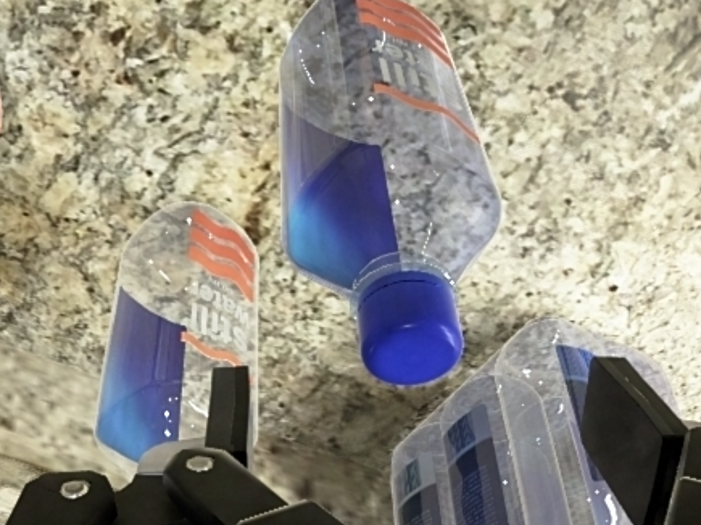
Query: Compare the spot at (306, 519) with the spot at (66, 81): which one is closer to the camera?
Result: The spot at (306, 519).
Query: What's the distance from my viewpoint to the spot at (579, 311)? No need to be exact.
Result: ~0.48 m.
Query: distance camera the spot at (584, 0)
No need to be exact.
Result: ~0.34 m.
